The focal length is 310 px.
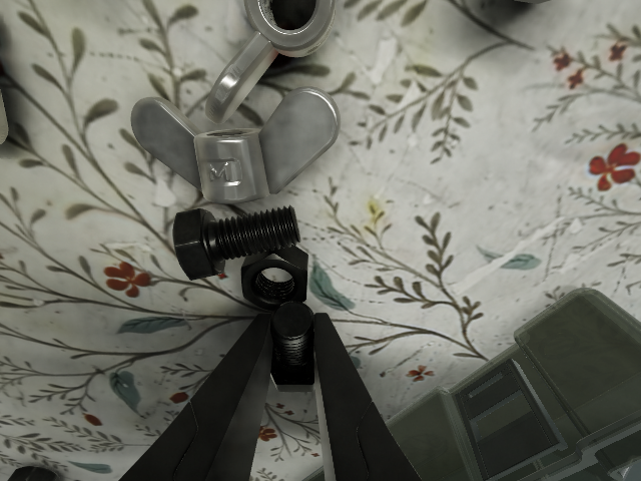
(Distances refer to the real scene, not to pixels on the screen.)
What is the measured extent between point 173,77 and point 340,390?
89 mm

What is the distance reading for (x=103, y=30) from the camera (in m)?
0.077

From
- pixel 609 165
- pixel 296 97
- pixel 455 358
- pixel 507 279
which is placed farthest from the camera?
pixel 455 358

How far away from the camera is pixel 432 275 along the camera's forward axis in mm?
113

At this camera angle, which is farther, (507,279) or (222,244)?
(507,279)

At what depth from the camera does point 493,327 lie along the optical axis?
125 millimetres

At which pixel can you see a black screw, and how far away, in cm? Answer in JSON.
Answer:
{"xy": [189, 234], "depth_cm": 8.4}

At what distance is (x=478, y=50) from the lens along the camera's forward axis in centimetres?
7.9

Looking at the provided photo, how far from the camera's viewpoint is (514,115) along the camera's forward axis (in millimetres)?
86

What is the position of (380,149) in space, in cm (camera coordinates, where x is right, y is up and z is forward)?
(1.7, 2.6, 9.1)

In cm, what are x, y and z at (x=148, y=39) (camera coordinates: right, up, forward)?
(-4.3, 5.0, 7.8)

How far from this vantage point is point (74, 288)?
0.116 metres

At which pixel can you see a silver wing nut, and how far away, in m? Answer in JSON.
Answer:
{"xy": [265, 166], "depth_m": 0.078}

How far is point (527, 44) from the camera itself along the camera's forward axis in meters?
0.078

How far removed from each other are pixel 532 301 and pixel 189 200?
12.9 cm

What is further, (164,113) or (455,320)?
(455,320)

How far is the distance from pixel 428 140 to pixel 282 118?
4.3 centimetres

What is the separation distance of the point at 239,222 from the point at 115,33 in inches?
2.18

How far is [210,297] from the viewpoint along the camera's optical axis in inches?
4.65
